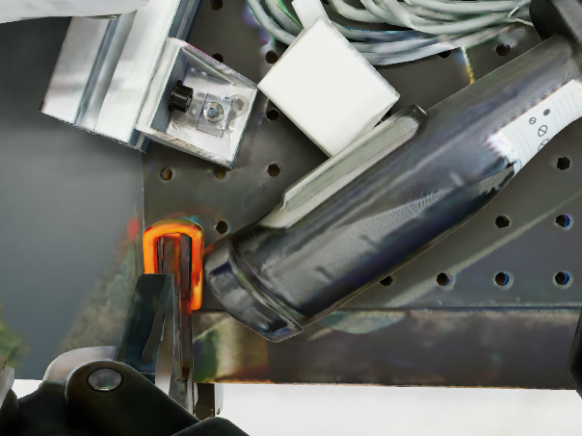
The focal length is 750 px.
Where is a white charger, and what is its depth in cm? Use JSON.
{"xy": [347, 83], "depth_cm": 30.6}
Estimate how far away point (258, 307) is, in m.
0.297
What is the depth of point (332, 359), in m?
0.352
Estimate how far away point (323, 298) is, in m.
0.301
